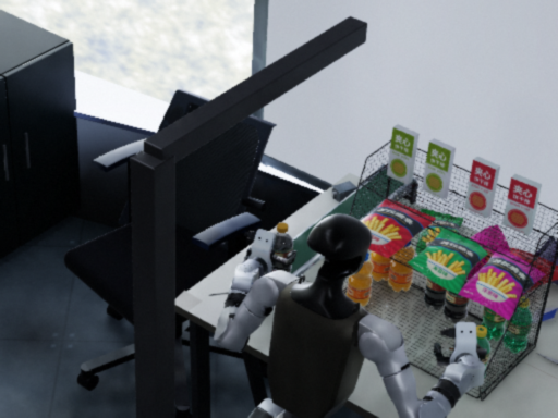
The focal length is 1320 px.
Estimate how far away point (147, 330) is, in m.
2.172
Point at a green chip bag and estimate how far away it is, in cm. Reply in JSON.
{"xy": [453, 260], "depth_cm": 320.4}
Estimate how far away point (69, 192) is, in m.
4.859
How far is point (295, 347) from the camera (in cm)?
288.6
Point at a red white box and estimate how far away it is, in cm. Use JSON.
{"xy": [520, 216], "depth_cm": 312.8}
